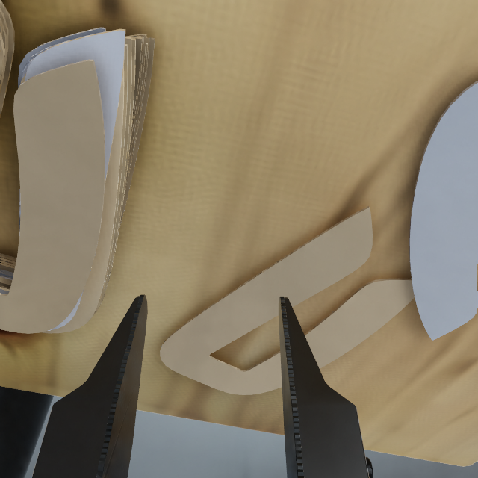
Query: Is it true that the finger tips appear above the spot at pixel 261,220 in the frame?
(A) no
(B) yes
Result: A
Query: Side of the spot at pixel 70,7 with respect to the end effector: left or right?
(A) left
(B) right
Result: A
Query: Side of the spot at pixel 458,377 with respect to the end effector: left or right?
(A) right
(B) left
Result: A
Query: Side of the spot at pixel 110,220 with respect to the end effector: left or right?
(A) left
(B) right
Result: A
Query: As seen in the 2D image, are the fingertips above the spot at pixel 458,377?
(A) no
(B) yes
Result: B
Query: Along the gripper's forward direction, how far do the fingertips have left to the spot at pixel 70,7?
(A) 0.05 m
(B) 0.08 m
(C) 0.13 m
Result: A
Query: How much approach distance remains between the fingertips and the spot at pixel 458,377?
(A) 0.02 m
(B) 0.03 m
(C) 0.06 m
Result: B
